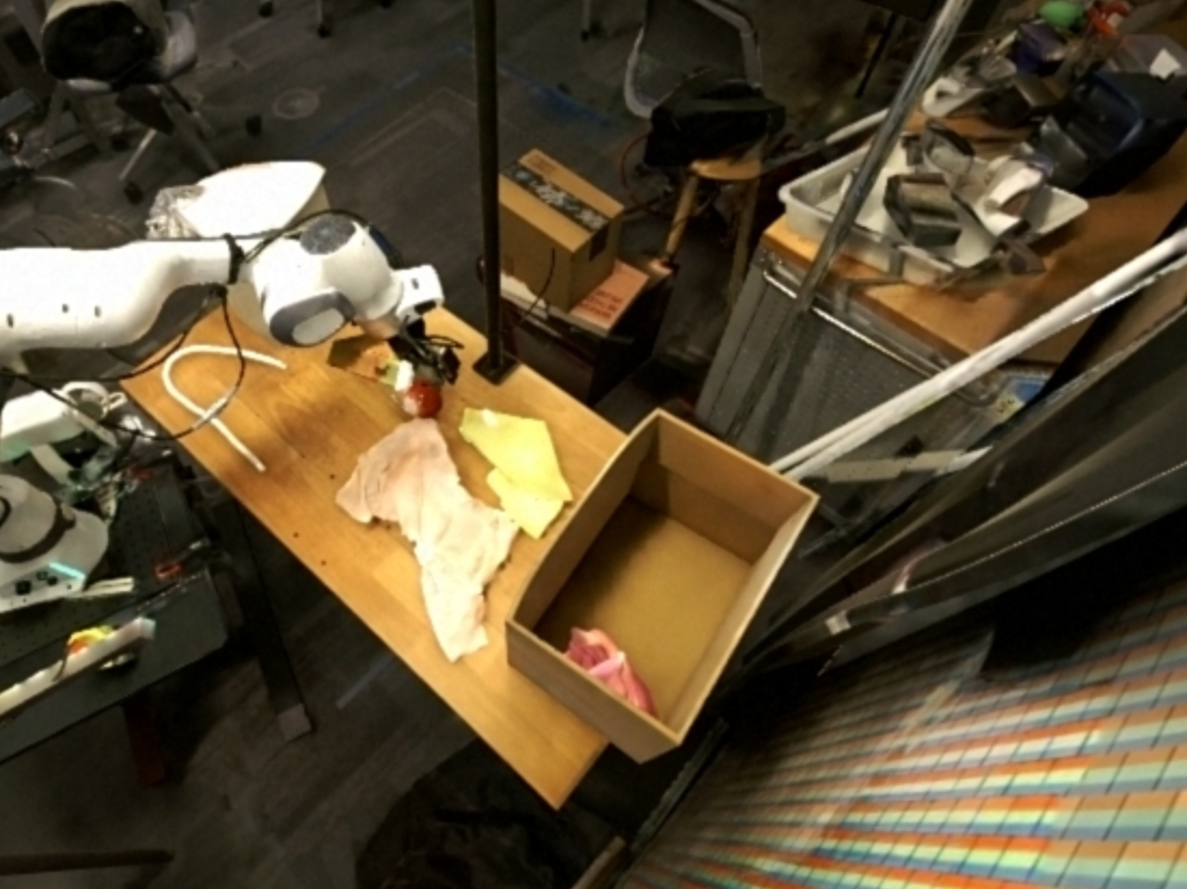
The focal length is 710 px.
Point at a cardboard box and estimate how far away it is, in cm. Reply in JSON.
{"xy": [633, 566], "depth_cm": 126.1}
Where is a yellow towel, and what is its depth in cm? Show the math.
Position in the image: (527, 488)
Edge pixels: (488, 481), (552, 446)
Apparent size = sqrt((552 - 488)^2 + (481 - 446)^2) = 73 px
Physical size ≈ 14.1 cm
Depth = focal length * physical size / apparent size = 710 * 14.1 / 73 = 137.1 cm
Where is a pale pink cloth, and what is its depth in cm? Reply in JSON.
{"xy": [411, 469], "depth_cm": 132.4}
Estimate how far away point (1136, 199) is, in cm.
156.0
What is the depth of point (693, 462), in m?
1.100
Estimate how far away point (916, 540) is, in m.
1.072
